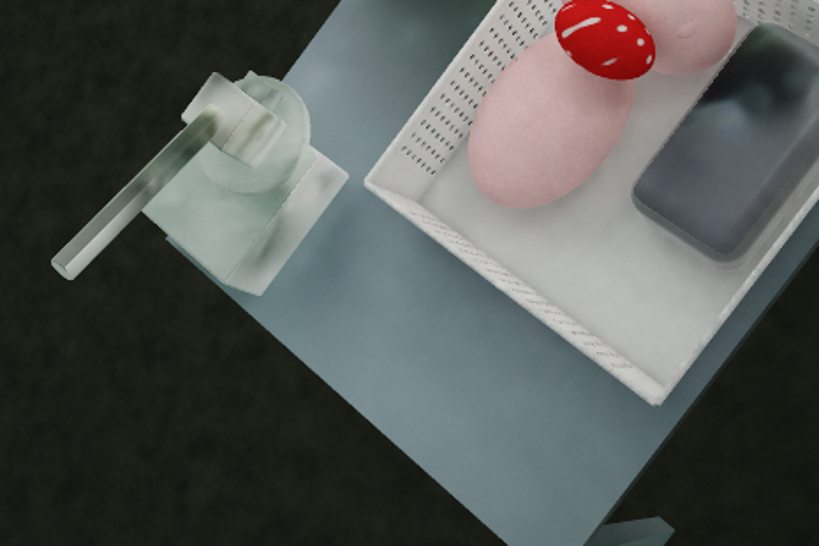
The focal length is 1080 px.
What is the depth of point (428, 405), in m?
1.010
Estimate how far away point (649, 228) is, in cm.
96.7
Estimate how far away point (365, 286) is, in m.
1.064
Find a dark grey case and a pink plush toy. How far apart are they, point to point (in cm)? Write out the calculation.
Dark grey case: at (781, 147), depth ≈ 86.4 cm
Pink plush toy: at (587, 66), depth ≈ 90.7 cm
Difference in the image plane ≈ 16.2 cm
Depth difference = 90.7 − 86.4 = 4.3 cm
Straight-line distance = √(difference in the image plane² + depth difference²) = √(16.2² + 4.3²) = 16.8 cm
